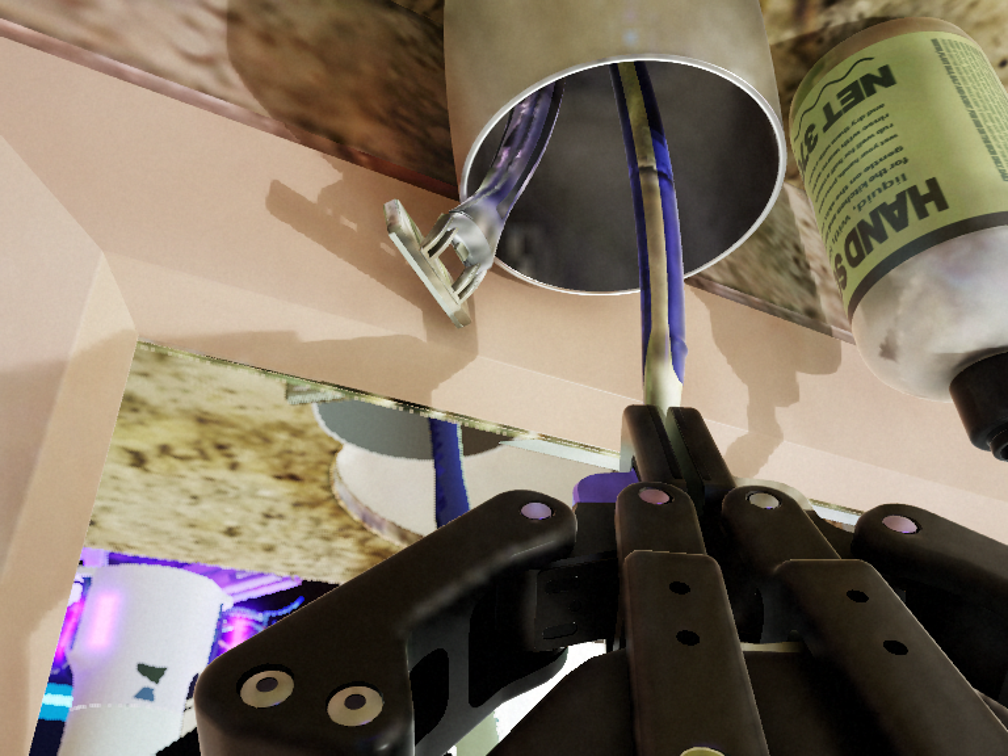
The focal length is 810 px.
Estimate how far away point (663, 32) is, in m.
0.168
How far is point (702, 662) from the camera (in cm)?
8.4
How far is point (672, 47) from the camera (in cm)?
16.7
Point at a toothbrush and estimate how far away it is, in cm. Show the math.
Pixel: (651, 167)
Endpoints: (636, 244), (680, 239)
Span in pixels = √((680 - 636)² + (244 - 239)²) = 44 px
Physical span ≈ 1.0 cm
Distance from the camera = focal length × physical span / span in pixels = 810 × 1.0 / 44 = 18.4 cm
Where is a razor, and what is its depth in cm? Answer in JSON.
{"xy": [488, 204], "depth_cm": 19.4}
